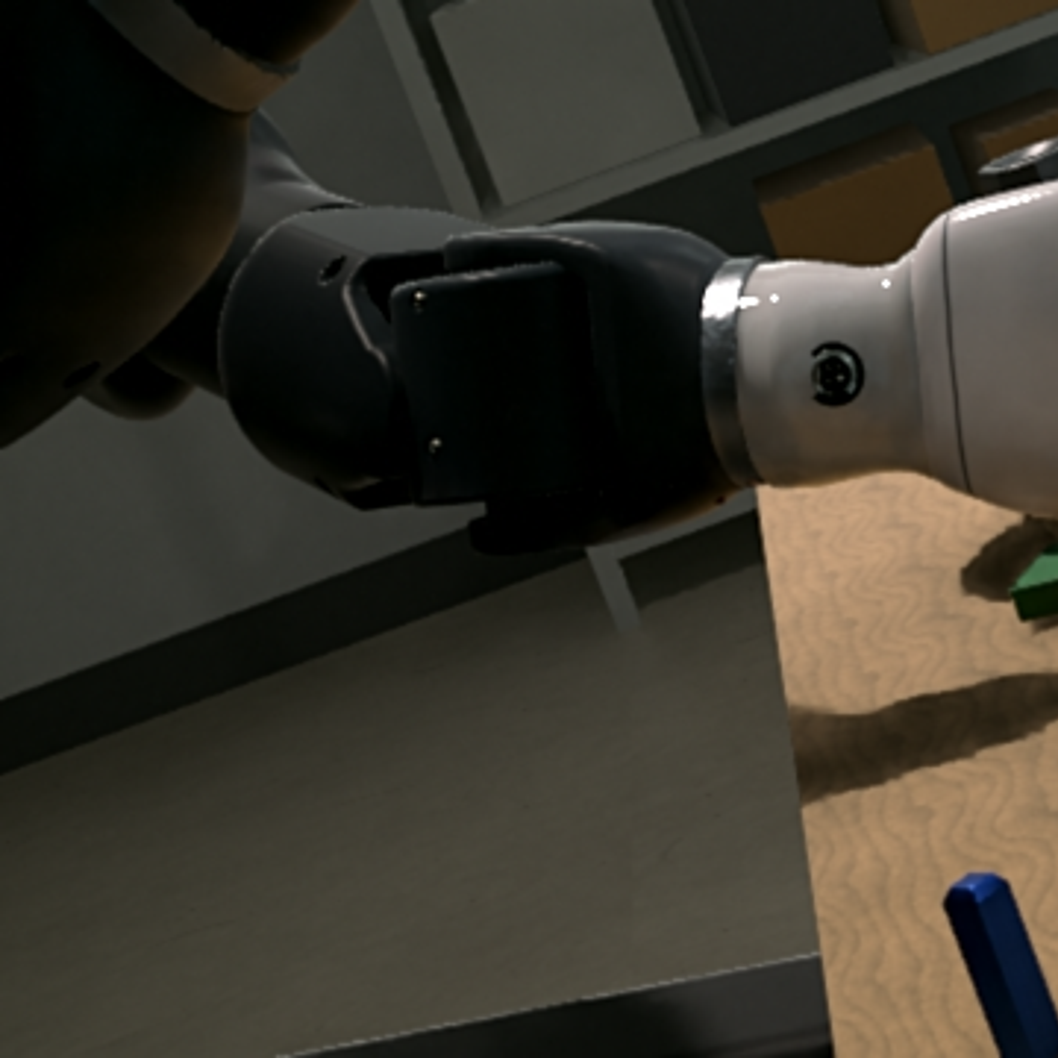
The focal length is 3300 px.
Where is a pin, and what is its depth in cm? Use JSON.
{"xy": [1012, 1000], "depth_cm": 56.8}
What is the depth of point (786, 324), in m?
0.77
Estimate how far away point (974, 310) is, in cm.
76.4
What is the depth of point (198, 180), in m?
0.44
